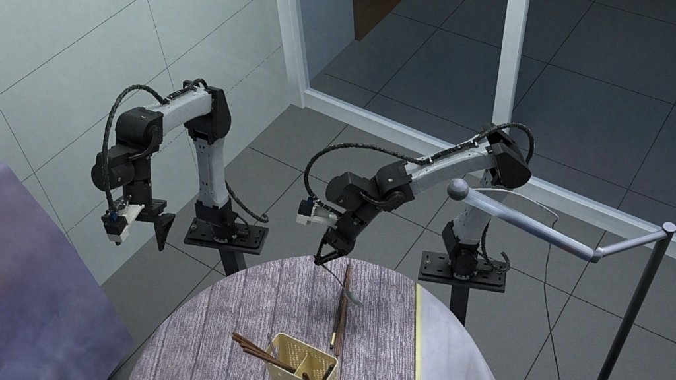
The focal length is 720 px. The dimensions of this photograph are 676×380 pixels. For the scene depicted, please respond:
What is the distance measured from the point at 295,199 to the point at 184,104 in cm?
152.0

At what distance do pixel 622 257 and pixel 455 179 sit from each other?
170.4 centimetres

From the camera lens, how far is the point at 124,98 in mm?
2486

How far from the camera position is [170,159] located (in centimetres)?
282.7

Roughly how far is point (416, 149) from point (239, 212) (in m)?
0.806

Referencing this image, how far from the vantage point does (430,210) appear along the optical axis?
2924 mm

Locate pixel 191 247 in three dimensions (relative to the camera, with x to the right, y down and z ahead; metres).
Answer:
(-0.584, 0.227, 2.874)

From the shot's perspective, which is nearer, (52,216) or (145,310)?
(52,216)

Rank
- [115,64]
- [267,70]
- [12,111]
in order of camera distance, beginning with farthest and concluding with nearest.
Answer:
[267,70]
[115,64]
[12,111]

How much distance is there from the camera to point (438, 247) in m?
2.799

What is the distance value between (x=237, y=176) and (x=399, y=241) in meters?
0.778

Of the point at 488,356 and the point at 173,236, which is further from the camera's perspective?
the point at 173,236

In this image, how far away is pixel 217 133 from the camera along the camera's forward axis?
162.5cm

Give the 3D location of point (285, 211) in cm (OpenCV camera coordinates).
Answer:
(-21.6, 8.8, 297.0)

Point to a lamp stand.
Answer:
[469, 196]

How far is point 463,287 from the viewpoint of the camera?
179.9 centimetres

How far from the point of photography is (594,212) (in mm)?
2774

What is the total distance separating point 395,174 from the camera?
1.487m
